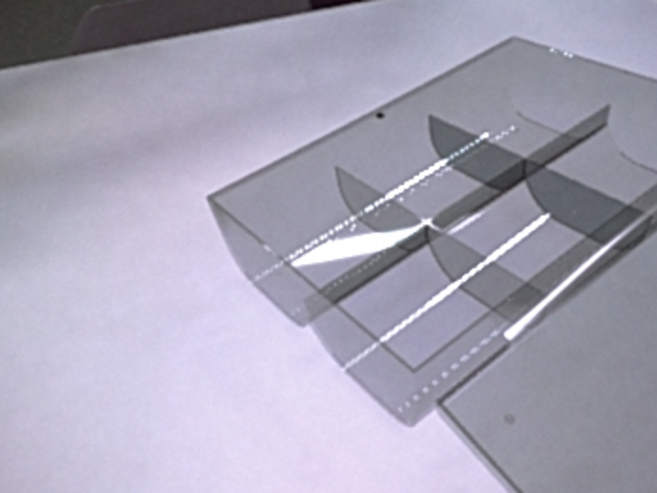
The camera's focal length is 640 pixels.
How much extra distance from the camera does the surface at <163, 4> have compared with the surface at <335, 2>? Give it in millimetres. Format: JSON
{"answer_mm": 569}
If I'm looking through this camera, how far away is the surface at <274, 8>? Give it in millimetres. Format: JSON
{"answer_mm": 1056}
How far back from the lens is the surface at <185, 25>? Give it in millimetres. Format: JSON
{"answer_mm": 1053}
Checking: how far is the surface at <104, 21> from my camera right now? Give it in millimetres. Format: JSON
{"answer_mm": 1120}
